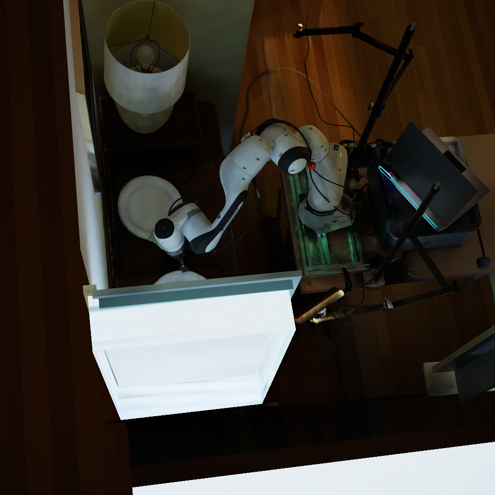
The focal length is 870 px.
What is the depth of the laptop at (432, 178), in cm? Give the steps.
Actual span ≈ 37.9 cm
Opposite edges: (396, 141), (465, 212)
Apparent span = √((465 - 396)² + (212 - 141)²) = 99 px
Depth = focal length · actual span / apparent span = 870 · 37.9 / 99 = 333.1 cm
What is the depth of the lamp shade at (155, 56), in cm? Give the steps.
Actual span ≈ 28.0 cm
Opposite edges: (104, 56), (188, 57)
Apparent span = √((188 - 104)² + (57 - 56)²) = 84 px
Depth = focal length · actual span / apparent span = 870 · 28.0 / 84 = 290.0 cm
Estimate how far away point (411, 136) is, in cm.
316.7
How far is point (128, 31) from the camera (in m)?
3.083
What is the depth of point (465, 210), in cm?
329.0
